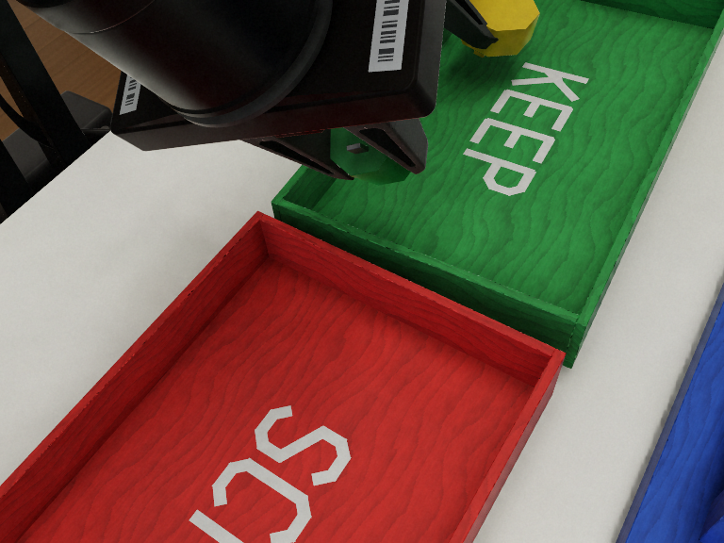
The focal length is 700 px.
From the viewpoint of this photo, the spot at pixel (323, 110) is 0.192 m away.
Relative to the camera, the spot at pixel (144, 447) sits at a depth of 0.275 m.
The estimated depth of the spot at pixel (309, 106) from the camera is 0.191 m.
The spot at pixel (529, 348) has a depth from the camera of 0.264 m.
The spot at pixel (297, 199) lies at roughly 0.330 m from the camera.
